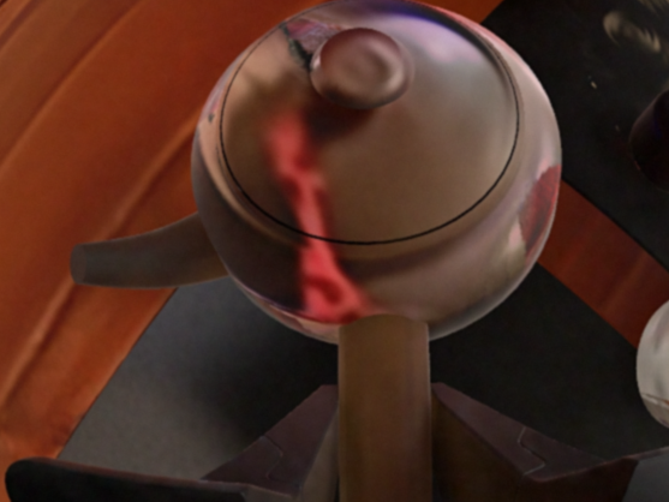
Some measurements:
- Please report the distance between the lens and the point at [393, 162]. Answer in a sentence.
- The range from the camera to the point at [393, 162] is 0.097 meters.
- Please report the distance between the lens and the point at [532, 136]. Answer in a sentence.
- The range from the camera to the point at [532, 136] is 0.106 meters.
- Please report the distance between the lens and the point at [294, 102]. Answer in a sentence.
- The range from the camera to the point at [294, 102] is 0.104 meters.
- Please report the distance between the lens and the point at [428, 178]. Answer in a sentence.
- The range from the camera to the point at [428, 178] is 0.096 meters.
